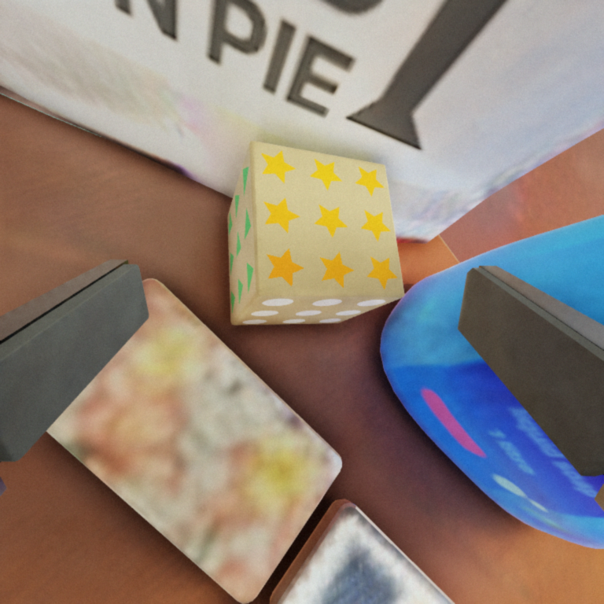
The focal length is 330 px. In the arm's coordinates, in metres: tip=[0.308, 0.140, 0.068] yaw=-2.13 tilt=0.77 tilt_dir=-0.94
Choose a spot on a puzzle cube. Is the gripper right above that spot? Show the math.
Puzzle cube: at (300, 270)
Spot straight below the gripper: (246, 336)
Error right in the image ≈ 0.006 m
Error up in the image ≈ 0.013 m
Image right, in the arm's axes = (cos(yaw), sin(yaw)) = (cos(-2.13), sin(-2.13)) = (-0.531, -0.848)
Image up, in the arm's axes = (-sin(yaw), cos(yaw)) = (0.848, -0.531)
Move = error right × image right + error up × image up = 0.006 × (-0.531, -0.848) + 0.013 × (0.848, -0.531) = (0.008, -0.012) m
New position = tip + move = (0.308, 0.140) + (0.008, -0.012) = (0.316, 0.128) m
Length of the move = √(0.008² + (-0.012)²) = 0.014 m
Lined up (within 0.02 m)? 0.014 < 0.02, so yes
